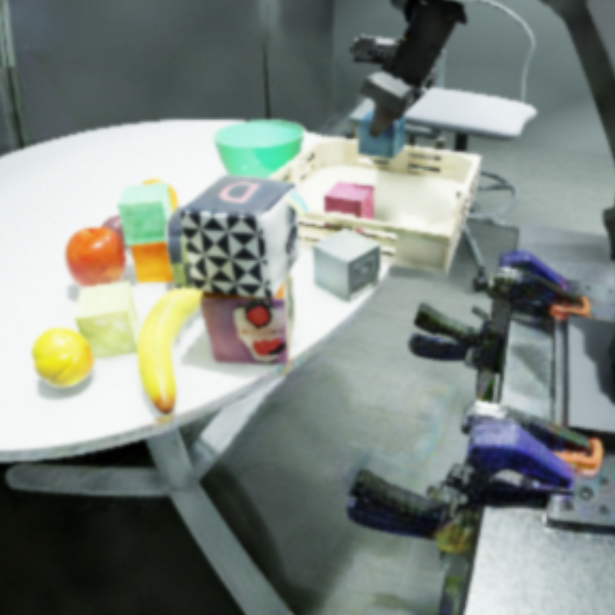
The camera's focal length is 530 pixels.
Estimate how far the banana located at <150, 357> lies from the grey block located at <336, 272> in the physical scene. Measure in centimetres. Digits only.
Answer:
22.2
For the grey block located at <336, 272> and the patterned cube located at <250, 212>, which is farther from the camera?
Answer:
grey block
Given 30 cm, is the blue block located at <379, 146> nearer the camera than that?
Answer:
no
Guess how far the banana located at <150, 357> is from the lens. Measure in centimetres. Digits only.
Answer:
46.8
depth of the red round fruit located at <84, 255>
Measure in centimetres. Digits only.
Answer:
57.1
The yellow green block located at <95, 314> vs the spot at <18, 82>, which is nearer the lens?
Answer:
yellow green block located at <95, 314>
